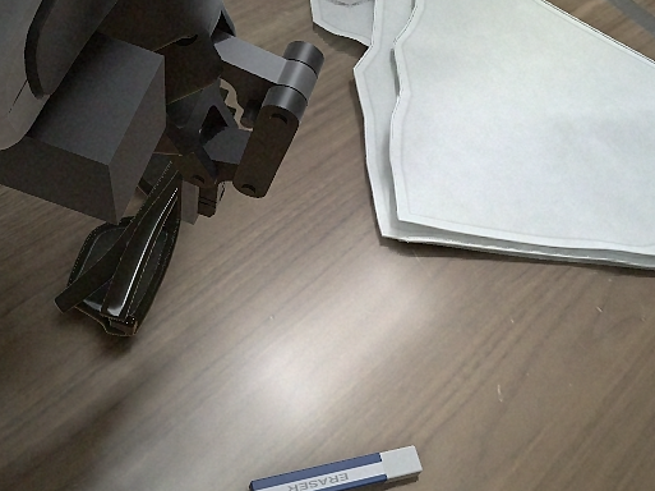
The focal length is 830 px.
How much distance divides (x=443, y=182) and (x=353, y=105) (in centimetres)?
7.8

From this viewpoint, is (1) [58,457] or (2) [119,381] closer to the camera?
(1) [58,457]

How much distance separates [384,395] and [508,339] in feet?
0.248

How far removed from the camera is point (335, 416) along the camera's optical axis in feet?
1.234

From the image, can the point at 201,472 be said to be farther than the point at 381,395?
No

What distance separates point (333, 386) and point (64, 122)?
10.18 inches

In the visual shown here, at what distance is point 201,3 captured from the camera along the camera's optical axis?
0.678 ft

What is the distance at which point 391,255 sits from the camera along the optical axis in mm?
432

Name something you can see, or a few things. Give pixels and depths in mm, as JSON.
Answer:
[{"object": "eraser", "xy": [324, 486], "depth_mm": 350}, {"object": "white cloth", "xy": [575, 111], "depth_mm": 495}]

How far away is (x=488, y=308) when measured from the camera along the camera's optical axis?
0.426 m

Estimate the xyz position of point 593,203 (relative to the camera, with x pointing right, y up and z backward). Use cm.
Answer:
(15.1, 2.4, -46.7)

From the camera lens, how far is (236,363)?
0.380m

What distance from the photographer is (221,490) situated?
13.69 inches

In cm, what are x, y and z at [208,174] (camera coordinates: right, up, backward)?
(-4.0, 2.4, -27.9)

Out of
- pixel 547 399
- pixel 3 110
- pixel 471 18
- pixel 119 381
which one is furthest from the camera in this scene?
pixel 471 18

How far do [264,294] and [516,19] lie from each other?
262 millimetres

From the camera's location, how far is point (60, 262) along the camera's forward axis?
39.0 centimetres

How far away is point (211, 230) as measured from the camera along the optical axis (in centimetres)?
41.7
